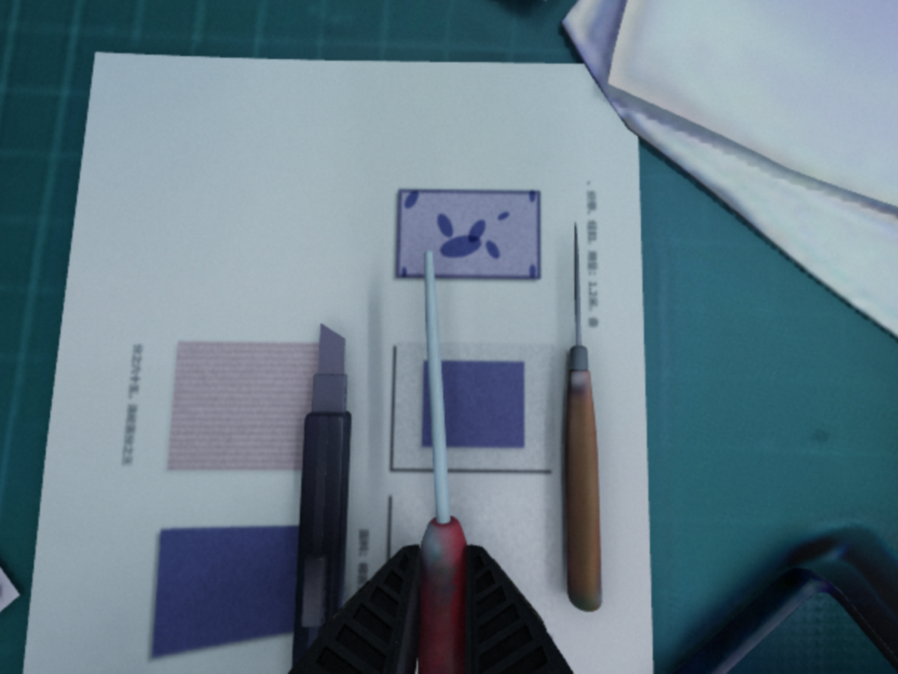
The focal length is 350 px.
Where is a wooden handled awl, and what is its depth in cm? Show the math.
Location: (585, 515)
Edge pixels: (574, 221), (585, 611)
Size in the image = √((585 − 574)² + (611 − 221)²) = 390 px
Real size ≈ 13.0 cm
Distance = focal length × real size ÷ size in the image = 350 × 13.0 ÷ 390 = 11.7 cm
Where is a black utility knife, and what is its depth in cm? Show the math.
Location: (325, 563)
Edge pixels: (300, 495), (348, 498)
Size in the image = √((348 − 300)² + (498 − 495)²) = 48 px
Real size ≈ 1.6 cm
Distance = focal length × real size ÷ size in the image = 350 × 1.6 ÷ 48 = 11.7 cm
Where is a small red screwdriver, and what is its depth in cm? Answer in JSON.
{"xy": [451, 617], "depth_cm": 9.0}
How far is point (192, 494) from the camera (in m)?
0.12
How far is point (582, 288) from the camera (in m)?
0.13
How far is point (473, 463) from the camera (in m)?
0.13
